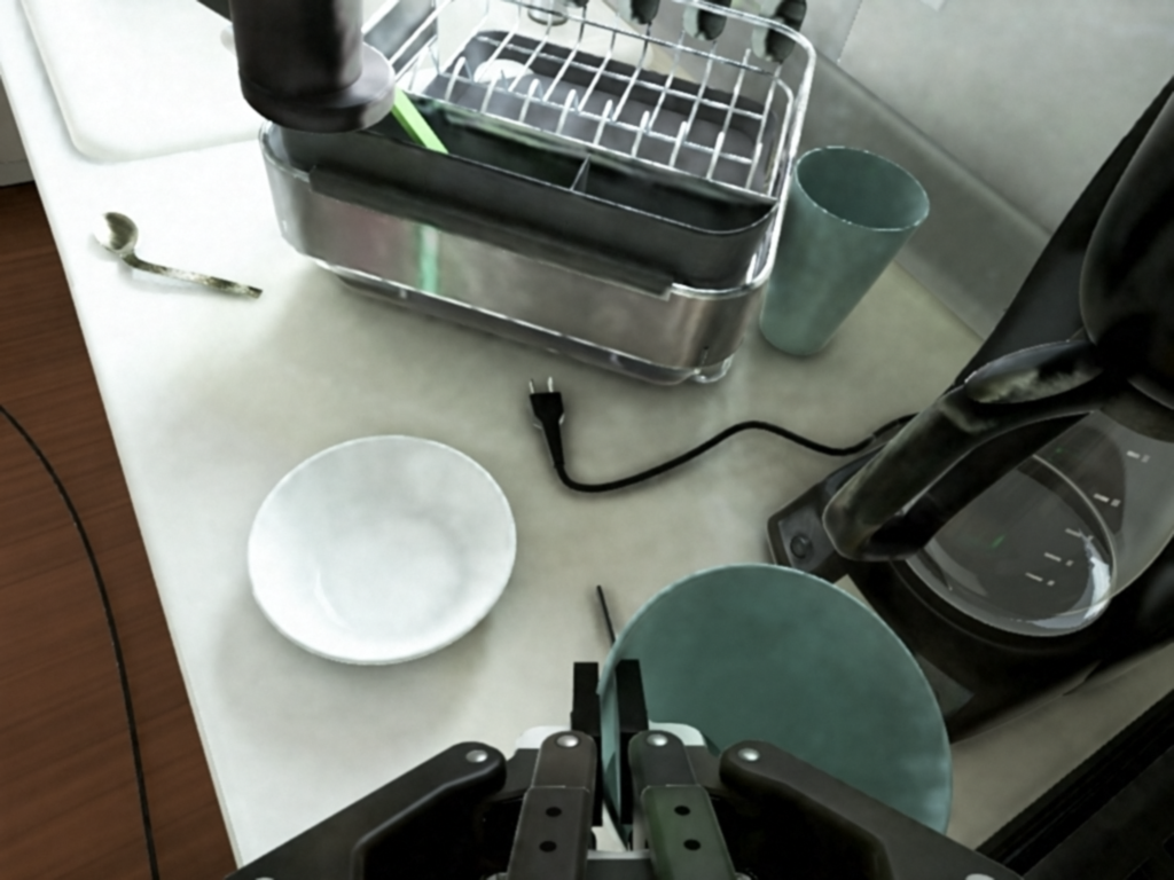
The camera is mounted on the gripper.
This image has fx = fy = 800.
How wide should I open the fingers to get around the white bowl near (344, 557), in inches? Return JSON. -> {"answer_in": 5.3}
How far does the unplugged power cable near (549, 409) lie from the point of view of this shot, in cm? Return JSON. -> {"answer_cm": 51.6}
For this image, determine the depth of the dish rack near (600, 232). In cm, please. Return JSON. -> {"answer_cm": 43.7}
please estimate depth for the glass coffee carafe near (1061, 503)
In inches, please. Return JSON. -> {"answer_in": 14.6}
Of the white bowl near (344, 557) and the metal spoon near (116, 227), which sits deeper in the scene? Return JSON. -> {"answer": "metal spoon"}
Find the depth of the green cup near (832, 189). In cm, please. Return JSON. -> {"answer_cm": 55.8}
